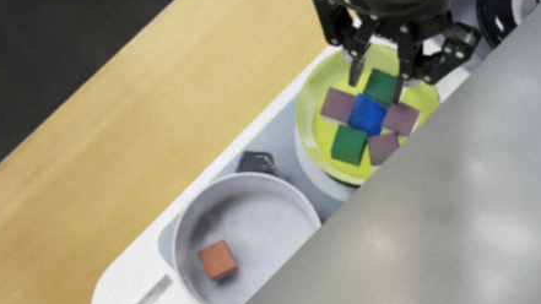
Q1. If I'm looking through this camera, how far away is the purple-brown block at [339, 109]? A rough figure will do.
A1. About 130 cm.

Q2. Could you estimate how far the reddish-brown block at [215, 255] is from the camera? A rough figure will do.
A2. About 128 cm.

Q3. What distance is there between the reddish-brown block at [215, 255] and the green block at [350, 144]? A rough figure will do.
A3. About 15 cm.

Q4. Estimate the camera's range to the green block at [350, 144]. A rough figure will do.
A4. About 129 cm.

